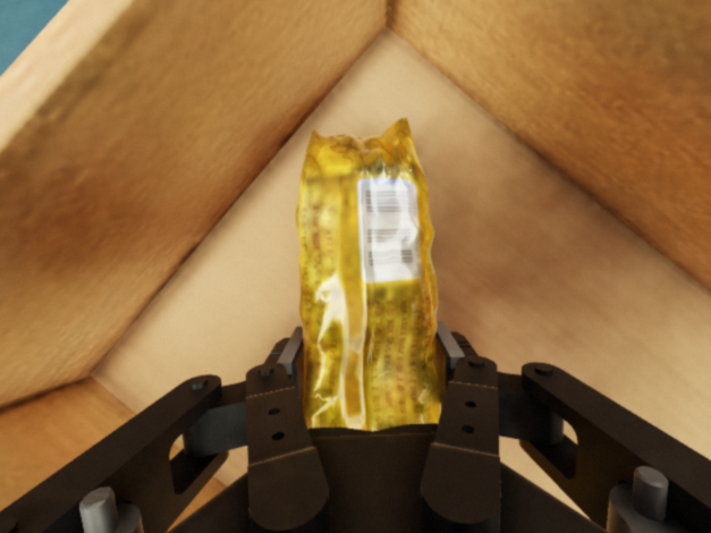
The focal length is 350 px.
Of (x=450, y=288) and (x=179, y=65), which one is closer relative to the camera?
(x=179, y=65)

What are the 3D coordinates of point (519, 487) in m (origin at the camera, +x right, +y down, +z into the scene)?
(0.030, 0.040, 0.066)

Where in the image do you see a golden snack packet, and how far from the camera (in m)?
(364, 375), 0.124 m

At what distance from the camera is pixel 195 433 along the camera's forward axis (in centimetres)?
10.3

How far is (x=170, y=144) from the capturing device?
0.123 metres

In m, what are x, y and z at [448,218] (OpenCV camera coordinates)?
(0.051, -0.026, 0.188)

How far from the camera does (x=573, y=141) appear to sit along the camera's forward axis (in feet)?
0.529

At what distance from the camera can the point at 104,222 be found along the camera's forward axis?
4.90 inches

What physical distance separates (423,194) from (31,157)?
11.2 cm

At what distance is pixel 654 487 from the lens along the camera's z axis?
2.48 inches

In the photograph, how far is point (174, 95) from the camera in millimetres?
110

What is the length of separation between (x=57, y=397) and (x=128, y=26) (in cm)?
16.7

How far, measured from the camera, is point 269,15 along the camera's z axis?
0.117m

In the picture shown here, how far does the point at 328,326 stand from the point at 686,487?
9.5 cm

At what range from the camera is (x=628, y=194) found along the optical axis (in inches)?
6.48

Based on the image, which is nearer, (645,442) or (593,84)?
(645,442)

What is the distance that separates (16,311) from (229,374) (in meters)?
0.094

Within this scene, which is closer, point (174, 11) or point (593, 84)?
point (174, 11)
